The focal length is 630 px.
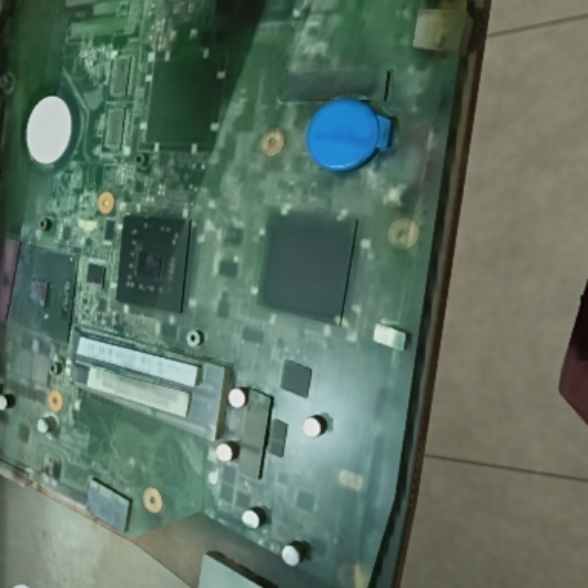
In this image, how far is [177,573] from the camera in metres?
0.234

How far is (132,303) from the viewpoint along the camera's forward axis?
0.238 meters

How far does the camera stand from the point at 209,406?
21.8 cm

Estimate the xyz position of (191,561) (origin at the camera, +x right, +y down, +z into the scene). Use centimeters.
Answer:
(-3.8, 9.8, 23.1)

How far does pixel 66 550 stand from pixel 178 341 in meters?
0.111

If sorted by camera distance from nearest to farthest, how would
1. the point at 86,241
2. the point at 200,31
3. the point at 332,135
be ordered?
the point at 332,135
the point at 200,31
the point at 86,241

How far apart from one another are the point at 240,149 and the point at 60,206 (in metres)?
0.092

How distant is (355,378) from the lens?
0.647 feet

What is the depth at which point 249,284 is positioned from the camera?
0.215 m

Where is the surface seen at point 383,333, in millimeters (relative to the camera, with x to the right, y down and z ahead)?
(26, 12, 190)

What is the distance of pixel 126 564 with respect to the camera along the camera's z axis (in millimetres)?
245

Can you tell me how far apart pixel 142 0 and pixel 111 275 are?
0.108 meters

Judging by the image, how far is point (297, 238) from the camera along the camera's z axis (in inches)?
8.06

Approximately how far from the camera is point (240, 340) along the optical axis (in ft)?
0.711

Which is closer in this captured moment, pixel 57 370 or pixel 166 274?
pixel 166 274

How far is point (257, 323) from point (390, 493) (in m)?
0.067

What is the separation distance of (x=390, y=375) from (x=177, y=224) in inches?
3.69

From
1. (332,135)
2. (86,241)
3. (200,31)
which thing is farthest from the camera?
(86,241)

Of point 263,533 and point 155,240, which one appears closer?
point 263,533

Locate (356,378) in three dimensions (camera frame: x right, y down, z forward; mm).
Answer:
(19, 26, 197)

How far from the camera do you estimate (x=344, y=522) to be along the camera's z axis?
0.652 feet

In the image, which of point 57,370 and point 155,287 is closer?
point 155,287
